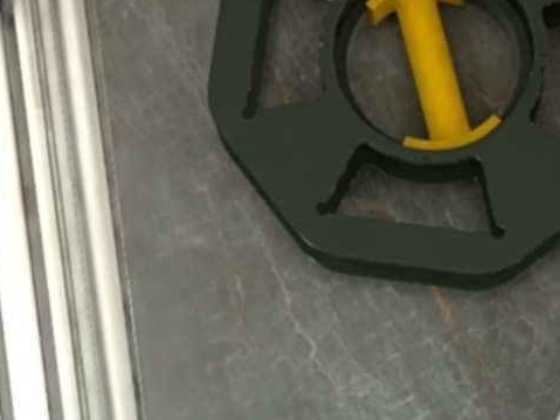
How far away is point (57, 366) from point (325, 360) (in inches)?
6.40

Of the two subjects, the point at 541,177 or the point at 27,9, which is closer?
the point at 541,177

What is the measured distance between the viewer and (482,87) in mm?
1707

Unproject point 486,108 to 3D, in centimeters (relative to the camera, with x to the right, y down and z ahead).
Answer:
(12.7, -6.2, 170.5)

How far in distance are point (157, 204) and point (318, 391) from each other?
152mm

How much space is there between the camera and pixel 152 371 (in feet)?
5.535

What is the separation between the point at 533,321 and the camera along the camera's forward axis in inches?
66.15

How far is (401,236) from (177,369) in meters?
0.170

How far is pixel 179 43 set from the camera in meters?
1.722

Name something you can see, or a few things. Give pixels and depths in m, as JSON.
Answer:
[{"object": "black cable reel", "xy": [305, 157], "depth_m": 1.630}]

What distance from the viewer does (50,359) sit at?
1.701 m

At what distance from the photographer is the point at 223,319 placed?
1.690 metres

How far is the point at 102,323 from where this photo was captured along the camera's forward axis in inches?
67.13

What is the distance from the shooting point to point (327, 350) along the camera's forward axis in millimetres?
1684

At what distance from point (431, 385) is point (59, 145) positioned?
0.912 feet

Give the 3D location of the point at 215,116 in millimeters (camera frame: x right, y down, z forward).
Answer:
(-38, -55, 1637)
